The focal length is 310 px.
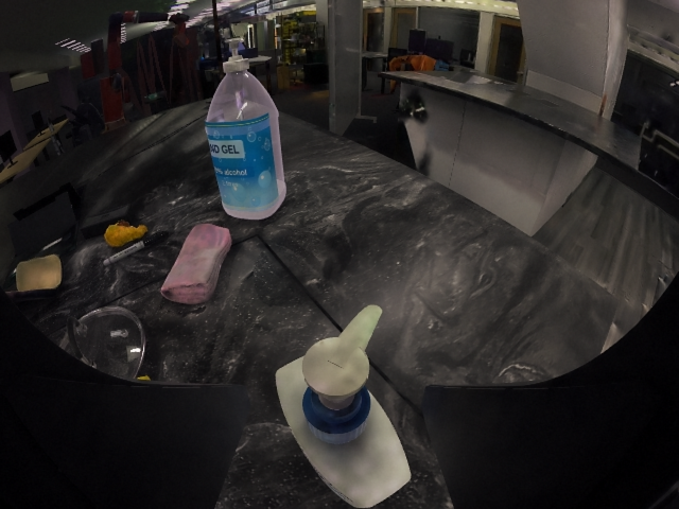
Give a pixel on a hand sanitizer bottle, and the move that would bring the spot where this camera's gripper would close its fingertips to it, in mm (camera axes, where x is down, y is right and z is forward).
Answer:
(244,177), offset (-173, -147, 349)

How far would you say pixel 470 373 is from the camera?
30.1 centimetres

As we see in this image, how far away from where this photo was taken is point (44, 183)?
75.3 cm

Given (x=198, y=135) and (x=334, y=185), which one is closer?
(x=334, y=185)

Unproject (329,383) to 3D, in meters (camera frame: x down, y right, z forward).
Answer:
(0.041, -0.003, 0.092)

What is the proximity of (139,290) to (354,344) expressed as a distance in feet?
1.38

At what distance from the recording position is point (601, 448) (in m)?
0.02

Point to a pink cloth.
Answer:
(206,259)

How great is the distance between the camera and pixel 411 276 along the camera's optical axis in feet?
1.37

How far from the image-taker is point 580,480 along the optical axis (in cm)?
2.5

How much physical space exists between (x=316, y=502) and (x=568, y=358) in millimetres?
338

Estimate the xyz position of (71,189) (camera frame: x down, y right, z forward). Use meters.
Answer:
(-0.169, -0.694, 0.564)

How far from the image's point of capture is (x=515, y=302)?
1.230ft

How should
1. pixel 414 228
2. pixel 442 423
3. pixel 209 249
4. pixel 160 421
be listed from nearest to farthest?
pixel 160 421, pixel 442 423, pixel 209 249, pixel 414 228

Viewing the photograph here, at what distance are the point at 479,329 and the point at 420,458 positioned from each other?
17.7 cm

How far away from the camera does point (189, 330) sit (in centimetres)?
34.4

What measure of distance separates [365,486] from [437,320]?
270 mm

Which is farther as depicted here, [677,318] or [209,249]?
[209,249]

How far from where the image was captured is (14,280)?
0.39m
